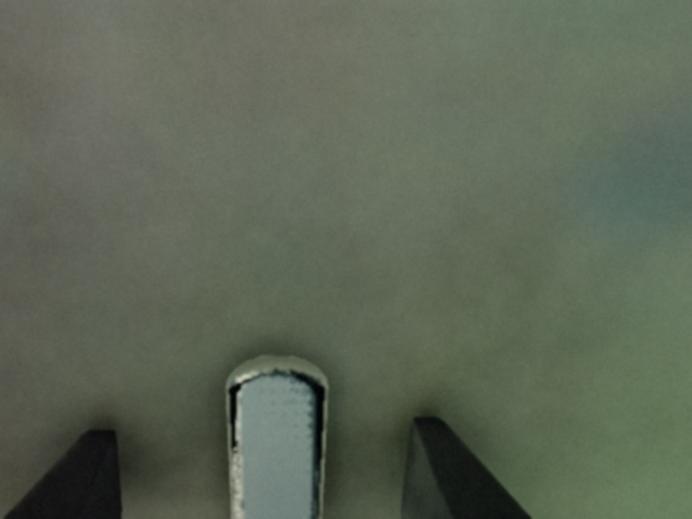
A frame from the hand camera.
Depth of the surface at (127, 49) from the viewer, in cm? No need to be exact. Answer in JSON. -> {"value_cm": 8}
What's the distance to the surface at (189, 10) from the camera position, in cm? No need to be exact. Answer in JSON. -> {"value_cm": 8}
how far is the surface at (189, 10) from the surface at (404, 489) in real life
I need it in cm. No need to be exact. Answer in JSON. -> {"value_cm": 6}
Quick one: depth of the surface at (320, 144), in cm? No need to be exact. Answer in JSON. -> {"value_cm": 9}
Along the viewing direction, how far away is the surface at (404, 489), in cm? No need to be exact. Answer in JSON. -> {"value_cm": 11}
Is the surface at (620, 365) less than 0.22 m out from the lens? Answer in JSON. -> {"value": true}
